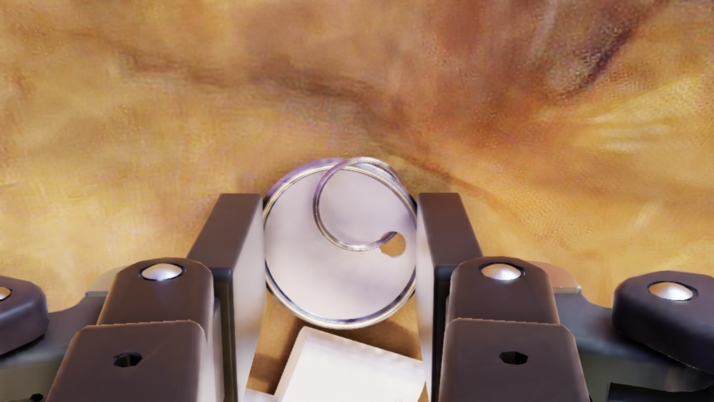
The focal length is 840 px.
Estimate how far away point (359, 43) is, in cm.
14.6
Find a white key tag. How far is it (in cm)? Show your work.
Location: (302, 233)
Opposite edges: (339, 157), (339, 329)
Apparent size = 329 − 157 = 172 px
Physical size ≈ 3.1 cm
Distance = focal length × physical size ÷ apparent size = 840 × 3.1 ÷ 172 = 15.1 cm
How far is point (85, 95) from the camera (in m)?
0.150
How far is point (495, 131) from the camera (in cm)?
14.0
